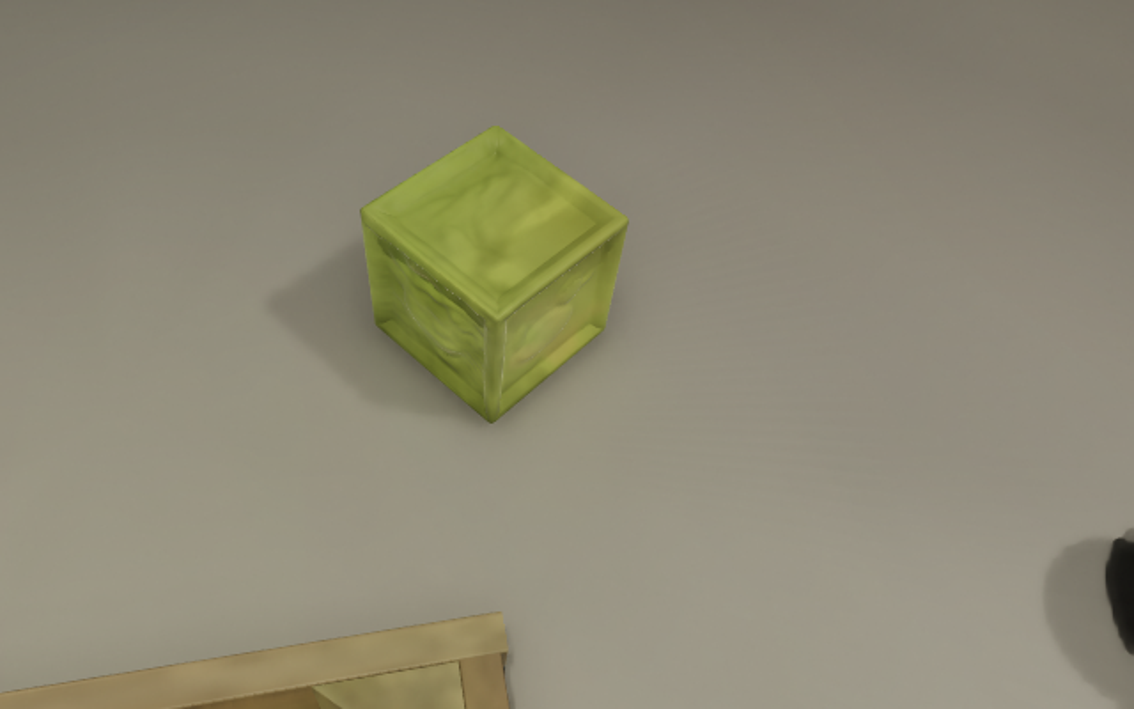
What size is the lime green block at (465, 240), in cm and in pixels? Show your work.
Real span ≈ 7.8 cm
Edges: (400, 184), (586, 344)
Apparent span = sqrt((586 - 400)^2 + (344 - 184)^2) = 245 px
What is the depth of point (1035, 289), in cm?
33.5
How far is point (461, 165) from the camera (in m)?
0.27
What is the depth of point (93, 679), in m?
0.18
